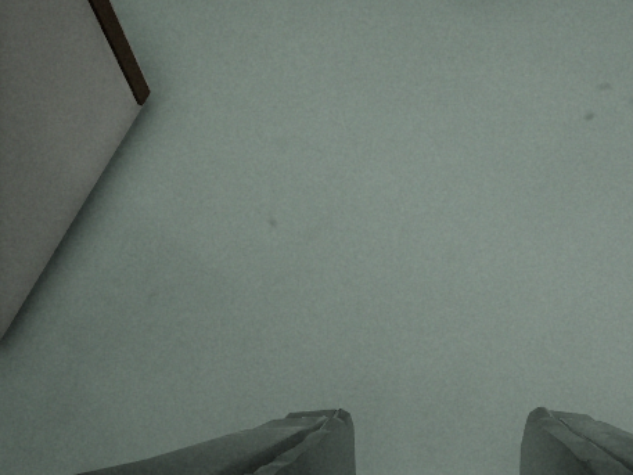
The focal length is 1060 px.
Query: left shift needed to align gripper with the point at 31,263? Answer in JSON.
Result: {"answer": true}
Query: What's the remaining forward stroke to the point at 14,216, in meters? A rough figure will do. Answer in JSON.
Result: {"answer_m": 0.07}
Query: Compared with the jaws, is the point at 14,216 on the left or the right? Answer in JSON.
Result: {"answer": "left"}
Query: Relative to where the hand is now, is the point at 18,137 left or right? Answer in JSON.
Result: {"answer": "left"}
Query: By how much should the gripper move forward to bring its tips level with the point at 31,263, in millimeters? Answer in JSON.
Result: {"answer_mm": 72}
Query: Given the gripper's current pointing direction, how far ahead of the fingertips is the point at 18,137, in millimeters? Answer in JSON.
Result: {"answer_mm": 70}
